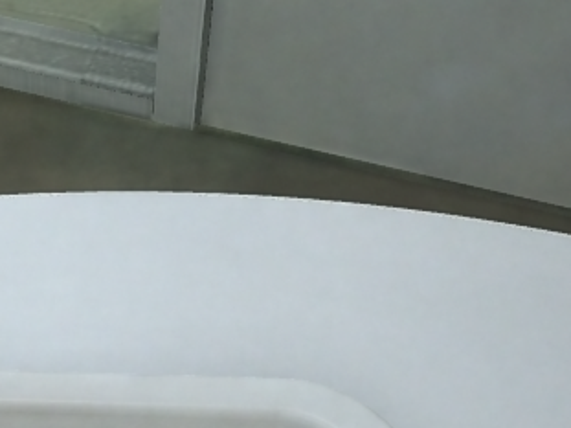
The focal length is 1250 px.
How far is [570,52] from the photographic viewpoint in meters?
1.44

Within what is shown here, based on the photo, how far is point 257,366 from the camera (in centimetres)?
34.7

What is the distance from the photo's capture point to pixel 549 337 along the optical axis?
1.214 feet

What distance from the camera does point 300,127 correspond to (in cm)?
158.1

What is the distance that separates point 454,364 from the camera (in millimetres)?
357

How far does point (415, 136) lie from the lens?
5.094 feet

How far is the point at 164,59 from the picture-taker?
156.1cm

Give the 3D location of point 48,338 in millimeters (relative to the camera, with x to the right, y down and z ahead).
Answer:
(-66, 35, 345)

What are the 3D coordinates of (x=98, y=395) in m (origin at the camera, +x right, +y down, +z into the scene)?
(-0.044, 0.043, 0.291)

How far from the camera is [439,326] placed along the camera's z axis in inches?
14.49

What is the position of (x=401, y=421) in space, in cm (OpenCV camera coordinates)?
(3.0, 5.5, 33.9)

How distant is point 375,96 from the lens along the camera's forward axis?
1529 millimetres
